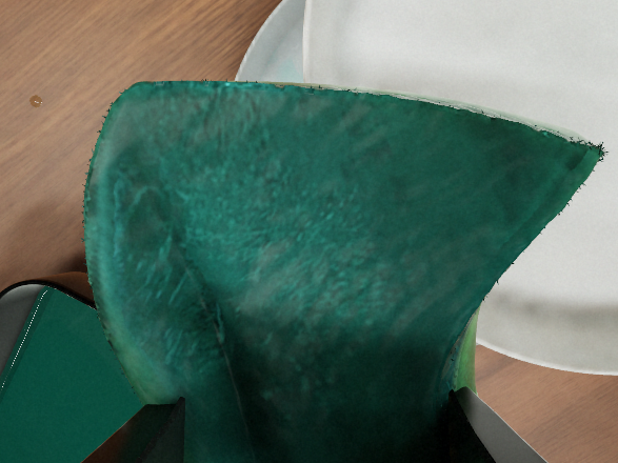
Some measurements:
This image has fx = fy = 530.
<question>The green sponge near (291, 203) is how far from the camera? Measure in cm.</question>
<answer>Close to 8 centimetres.</answer>
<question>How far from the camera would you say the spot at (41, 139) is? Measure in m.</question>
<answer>0.27 metres.</answer>
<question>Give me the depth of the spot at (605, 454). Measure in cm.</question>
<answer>Around 30 centimetres.</answer>
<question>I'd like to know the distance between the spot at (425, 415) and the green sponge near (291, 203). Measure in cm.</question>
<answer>About 4 centimetres, straight-line.</answer>
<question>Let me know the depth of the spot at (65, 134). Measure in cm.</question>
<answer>Its depth is about 27 centimetres.</answer>
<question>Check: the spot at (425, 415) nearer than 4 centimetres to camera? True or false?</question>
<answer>False.</answer>
